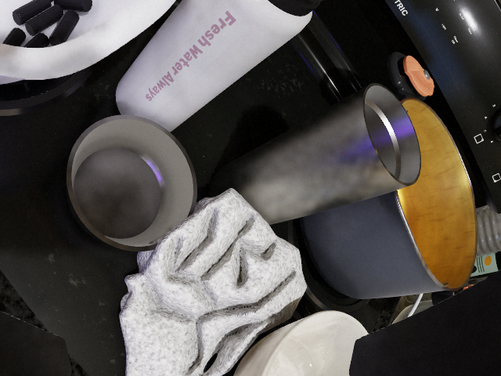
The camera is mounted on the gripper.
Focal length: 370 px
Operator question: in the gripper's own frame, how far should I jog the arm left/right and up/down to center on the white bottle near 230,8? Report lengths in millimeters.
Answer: 11 mm right and 120 mm up
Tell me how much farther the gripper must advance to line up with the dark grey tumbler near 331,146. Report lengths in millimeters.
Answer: 167 mm
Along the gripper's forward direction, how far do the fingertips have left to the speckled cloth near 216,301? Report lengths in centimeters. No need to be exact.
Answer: 20 cm
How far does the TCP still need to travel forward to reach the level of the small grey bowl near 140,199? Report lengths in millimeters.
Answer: 246 mm
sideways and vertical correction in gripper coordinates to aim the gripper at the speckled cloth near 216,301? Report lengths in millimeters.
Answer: 3 mm right and 95 mm down
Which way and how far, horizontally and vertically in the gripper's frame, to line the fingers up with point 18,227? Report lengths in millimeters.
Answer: 152 mm left and 29 mm down
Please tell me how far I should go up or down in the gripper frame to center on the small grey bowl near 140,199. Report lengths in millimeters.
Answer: 19 mm down
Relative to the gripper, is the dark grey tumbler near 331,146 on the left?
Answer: no
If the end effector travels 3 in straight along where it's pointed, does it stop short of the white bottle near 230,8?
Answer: yes
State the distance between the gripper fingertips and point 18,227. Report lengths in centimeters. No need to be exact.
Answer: 24 cm
